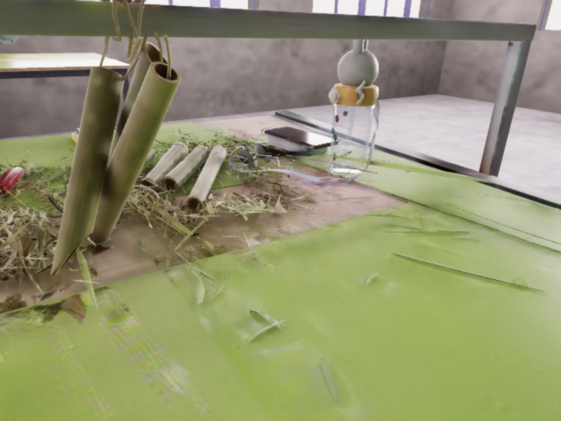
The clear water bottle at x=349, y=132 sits 75.1cm from the camera.
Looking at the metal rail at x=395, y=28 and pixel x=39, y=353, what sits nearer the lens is pixel x=39, y=353.
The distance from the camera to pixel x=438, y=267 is 50.3cm.
